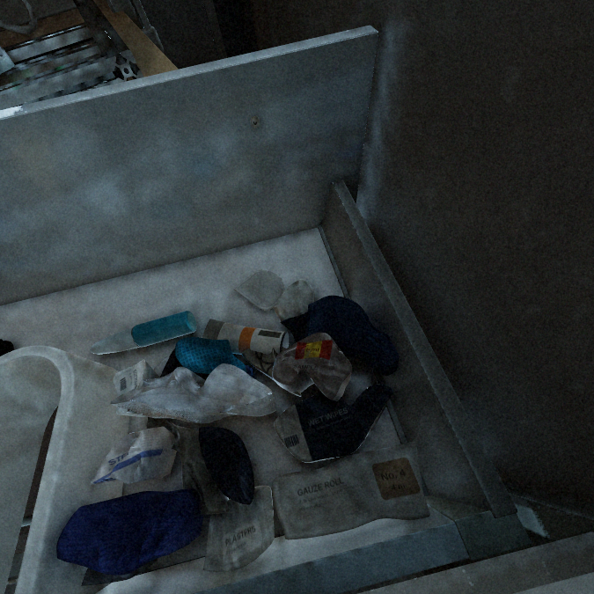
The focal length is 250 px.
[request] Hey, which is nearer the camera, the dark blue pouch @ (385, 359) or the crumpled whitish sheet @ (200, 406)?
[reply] The crumpled whitish sheet, it seems.
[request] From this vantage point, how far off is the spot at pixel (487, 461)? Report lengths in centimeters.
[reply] Estimated at 15.1 cm.
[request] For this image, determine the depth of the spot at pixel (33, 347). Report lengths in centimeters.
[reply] I'd estimate 22.6 cm.
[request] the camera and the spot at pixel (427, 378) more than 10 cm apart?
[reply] Yes
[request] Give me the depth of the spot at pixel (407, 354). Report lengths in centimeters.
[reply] Looks like 20.0 cm.
